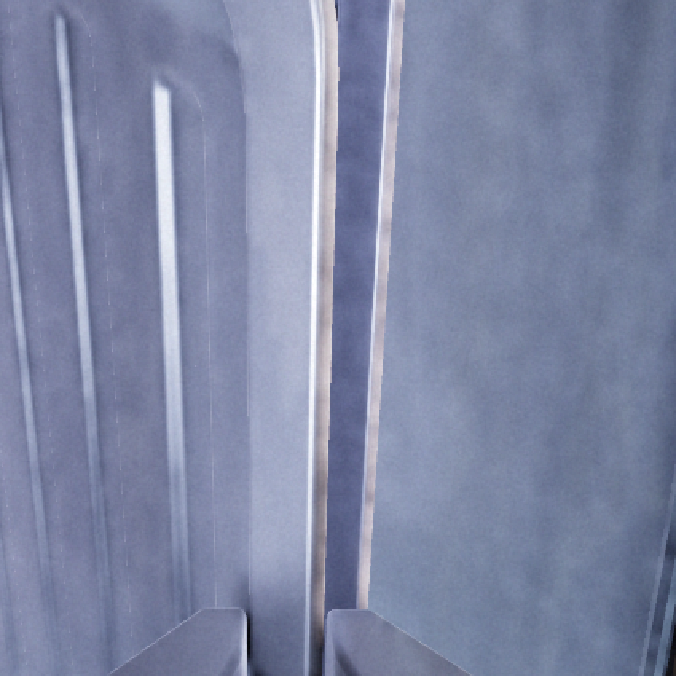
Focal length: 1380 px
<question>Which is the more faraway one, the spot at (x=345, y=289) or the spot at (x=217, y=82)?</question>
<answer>the spot at (x=345, y=289)</answer>
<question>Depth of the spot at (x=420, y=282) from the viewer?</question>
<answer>23.0 centimetres</answer>
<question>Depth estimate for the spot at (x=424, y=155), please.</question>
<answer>22.0 centimetres</answer>
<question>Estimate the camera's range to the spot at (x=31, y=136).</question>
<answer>14.1 centimetres</answer>
